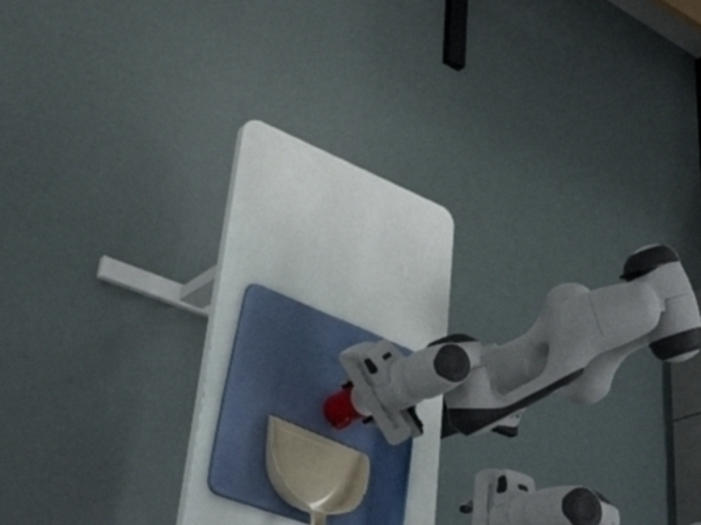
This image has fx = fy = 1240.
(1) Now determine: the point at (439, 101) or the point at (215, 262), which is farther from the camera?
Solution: the point at (439, 101)
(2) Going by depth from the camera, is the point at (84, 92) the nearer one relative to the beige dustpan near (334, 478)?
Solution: no
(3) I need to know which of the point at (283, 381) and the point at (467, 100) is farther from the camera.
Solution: the point at (467, 100)
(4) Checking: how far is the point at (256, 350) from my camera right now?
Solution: 2.34 m
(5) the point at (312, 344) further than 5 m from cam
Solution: no
